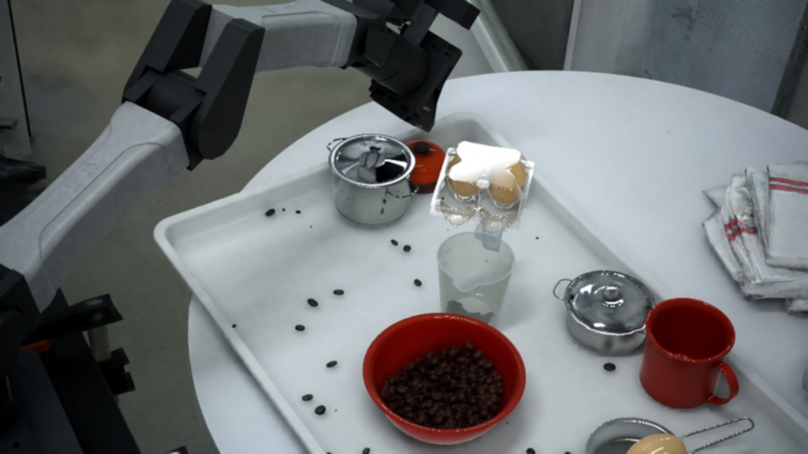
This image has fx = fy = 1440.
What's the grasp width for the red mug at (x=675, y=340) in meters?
I'd say 0.09 meters.
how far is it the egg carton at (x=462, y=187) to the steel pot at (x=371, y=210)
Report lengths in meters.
Estimated: 0.11 meters.
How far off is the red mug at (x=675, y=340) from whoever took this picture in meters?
It's roughly 1.52 meters from the lens.
